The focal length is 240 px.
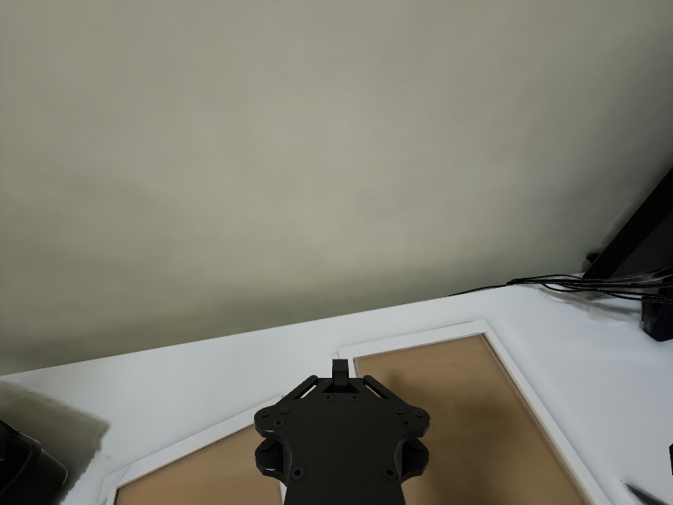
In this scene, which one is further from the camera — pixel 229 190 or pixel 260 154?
pixel 229 190

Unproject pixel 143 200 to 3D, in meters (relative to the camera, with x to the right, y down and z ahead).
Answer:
(-0.240, -0.065, 0.302)

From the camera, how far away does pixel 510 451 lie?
10.81 inches

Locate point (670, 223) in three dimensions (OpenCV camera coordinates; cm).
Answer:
(37.8, -3.3, 27.4)

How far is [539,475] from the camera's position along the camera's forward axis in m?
0.258

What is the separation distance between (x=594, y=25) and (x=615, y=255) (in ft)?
0.876

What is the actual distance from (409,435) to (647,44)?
1.430 feet

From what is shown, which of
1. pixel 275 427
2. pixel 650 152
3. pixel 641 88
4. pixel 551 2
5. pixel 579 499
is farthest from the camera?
pixel 650 152

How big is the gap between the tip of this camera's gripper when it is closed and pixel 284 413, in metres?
0.076

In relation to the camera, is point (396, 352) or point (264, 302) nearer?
point (396, 352)

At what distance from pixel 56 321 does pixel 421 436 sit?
62.4 cm

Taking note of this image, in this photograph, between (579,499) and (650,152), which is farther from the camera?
(650,152)

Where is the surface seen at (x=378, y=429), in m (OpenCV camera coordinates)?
(0.020, 0.084, 0.116)

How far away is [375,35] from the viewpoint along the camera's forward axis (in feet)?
0.729

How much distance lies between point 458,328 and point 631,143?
33.6cm

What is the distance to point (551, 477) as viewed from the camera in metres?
0.256

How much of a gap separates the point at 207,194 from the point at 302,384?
0.850 feet

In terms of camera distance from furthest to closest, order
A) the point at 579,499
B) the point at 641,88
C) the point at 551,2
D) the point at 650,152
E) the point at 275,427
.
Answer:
1. the point at 650,152
2. the point at 641,88
3. the point at 579,499
4. the point at 551,2
5. the point at 275,427

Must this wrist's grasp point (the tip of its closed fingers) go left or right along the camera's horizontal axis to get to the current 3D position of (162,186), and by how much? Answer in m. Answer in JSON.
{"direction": "left", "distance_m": 0.213}

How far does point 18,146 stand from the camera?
0.250 m

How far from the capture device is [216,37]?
0.212 m

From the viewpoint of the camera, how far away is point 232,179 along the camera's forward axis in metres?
0.296

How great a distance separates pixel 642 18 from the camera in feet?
0.773

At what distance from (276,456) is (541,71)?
1.331ft

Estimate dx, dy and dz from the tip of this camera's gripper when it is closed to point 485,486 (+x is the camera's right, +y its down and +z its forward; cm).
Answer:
(15.5, 15.7, 6.4)

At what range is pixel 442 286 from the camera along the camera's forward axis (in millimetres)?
486

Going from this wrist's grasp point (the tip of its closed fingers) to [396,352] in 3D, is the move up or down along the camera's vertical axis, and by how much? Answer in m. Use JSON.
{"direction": "down", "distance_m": 0.063}
